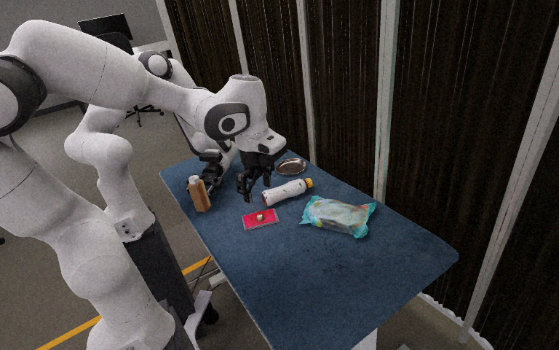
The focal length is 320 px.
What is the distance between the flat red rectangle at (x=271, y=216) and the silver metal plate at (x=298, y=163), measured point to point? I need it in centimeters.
~37.3 cm

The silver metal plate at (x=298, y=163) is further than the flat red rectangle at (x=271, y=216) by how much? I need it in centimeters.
~28.9 cm

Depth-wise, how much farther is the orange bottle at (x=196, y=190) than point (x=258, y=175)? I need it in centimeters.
~32.4 cm

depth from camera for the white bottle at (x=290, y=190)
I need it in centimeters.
~122.1 cm

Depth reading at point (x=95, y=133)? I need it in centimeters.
~101.4 cm

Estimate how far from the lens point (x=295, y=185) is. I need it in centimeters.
~122.6 cm

